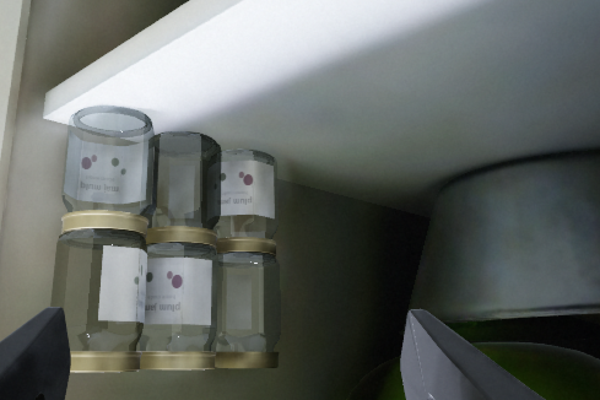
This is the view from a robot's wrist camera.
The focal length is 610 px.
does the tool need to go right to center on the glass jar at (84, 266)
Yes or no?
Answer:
No.
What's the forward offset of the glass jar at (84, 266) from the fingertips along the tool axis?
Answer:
16.5 centimeters or so.
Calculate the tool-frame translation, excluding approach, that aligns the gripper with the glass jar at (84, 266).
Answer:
Move the gripper 7.8 centimeters left and 11.2 centimeters down.
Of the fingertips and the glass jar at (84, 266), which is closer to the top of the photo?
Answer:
The glass jar at (84, 266) is closer to the top edge than the fingertips.
